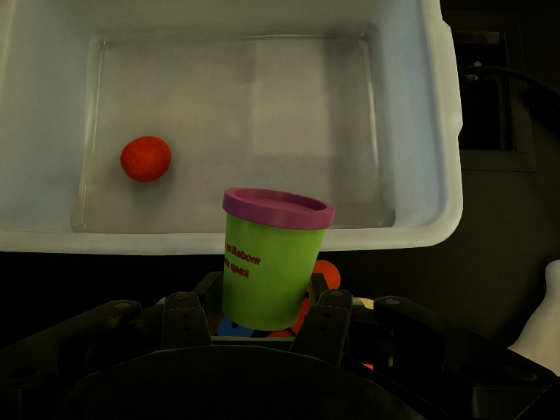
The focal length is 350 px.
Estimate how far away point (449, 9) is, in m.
0.402
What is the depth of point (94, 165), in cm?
36.3
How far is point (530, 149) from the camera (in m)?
0.367
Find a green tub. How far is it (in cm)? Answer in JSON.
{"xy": [259, 283], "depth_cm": 14.5}
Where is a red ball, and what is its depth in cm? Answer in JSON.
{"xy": [154, 152], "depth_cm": 32.1}
